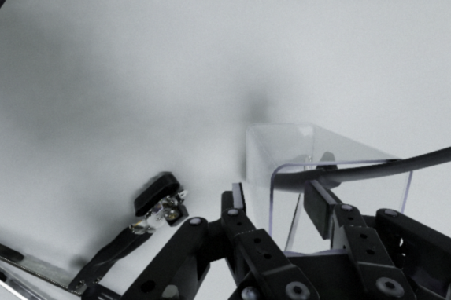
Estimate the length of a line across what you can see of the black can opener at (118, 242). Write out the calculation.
True size ≈ 20.2 cm
Edges: (69, 283), (183, 189)
Size in pixels = √((183 - 69)² + (283 - 189)²) = 148 px
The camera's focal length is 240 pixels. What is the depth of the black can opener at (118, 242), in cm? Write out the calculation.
Depth = focal length × true size / size in pixels = 240 × 20.2 / 148 = 32.8 cm
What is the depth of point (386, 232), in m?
0.112
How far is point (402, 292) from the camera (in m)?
0.063
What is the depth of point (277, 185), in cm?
26.2
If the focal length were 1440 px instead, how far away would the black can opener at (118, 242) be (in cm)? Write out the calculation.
Depth = focal length × true size / size in pixels = 1440 × 20.2 / 148 = 196.5 cm
